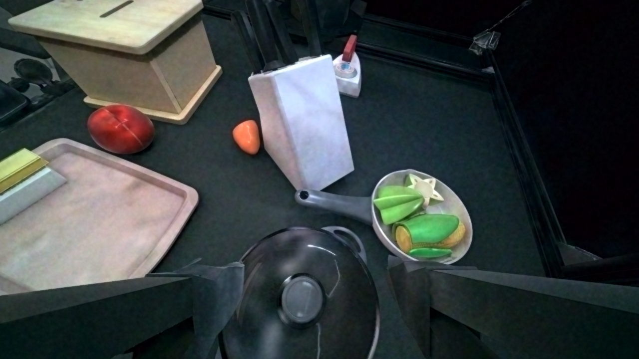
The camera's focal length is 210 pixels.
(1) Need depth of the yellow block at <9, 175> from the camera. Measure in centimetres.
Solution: approx. 21 cm
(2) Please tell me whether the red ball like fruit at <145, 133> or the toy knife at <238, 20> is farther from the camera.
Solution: the red ball like fruit
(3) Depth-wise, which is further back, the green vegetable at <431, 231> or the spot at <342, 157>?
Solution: the spot at <342, 157>
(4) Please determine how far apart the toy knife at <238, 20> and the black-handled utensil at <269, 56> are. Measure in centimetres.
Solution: approx. 5 cm
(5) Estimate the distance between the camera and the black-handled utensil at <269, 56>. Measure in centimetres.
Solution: approx. 19 cm
